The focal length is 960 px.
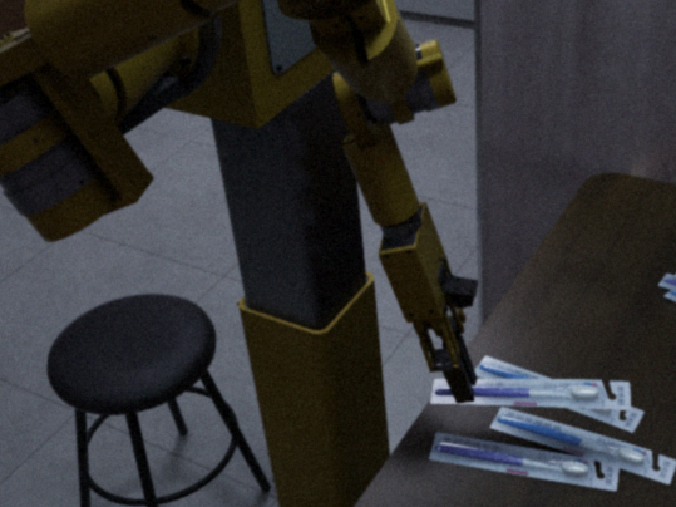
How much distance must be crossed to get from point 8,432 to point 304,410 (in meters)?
1.142

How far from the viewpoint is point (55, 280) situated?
2.844 metres

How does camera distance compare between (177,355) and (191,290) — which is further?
(191,290)

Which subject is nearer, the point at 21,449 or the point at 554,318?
the point at 554,318

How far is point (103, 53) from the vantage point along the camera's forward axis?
2.389 ft

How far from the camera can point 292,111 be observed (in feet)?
3.826

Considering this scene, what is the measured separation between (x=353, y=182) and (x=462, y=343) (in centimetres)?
36.0

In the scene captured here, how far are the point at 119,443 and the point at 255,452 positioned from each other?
33.1 cm

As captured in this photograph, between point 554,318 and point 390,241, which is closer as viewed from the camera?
point 390,241

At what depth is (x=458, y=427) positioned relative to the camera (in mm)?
1220

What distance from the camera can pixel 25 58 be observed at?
2.473 feet

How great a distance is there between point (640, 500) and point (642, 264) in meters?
0.457

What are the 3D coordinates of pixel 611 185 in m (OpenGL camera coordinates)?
(0.468, 0.117, -1.636)

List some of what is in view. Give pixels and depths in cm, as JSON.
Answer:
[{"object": "purple toothbrush packet", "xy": [570, 394], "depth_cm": 107.3}, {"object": "stool", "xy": [168, 333], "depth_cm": 186.2}]

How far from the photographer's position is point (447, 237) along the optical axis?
111.42 inches

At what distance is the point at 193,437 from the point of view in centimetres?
227.6

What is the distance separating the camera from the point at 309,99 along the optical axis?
3.892ft

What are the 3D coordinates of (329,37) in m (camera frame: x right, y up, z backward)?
(-0.006, 0.161, -0.716)
